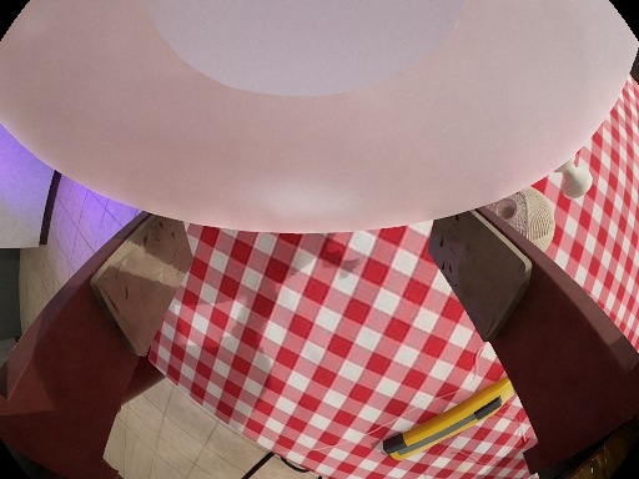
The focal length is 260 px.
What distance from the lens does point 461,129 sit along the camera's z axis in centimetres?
1.8

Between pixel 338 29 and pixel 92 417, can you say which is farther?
pixel 338 29

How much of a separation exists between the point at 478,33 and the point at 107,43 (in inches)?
0.92

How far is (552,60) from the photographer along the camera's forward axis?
0.036ft

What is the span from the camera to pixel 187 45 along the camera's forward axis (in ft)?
0.41

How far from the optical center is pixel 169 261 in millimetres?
61

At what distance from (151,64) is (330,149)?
15 mm

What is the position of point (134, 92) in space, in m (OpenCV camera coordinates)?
(-0.013, -0.011, 0.013)

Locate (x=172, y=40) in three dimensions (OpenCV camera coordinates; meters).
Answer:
(-0.098, -0.133, 0.117)

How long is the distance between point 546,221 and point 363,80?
148 mm

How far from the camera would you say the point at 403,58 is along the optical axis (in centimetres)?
13.0

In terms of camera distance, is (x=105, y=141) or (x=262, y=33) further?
(x=262, y=33)

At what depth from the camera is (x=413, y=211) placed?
1.45 inches

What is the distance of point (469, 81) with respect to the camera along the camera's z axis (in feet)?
0.05

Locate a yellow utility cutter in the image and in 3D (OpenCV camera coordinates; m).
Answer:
(426,433), at (0.094, 0.171, 0.169)

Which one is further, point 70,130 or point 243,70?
point 243,70

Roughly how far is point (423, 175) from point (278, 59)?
0.592 feet

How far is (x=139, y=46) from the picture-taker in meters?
0.01
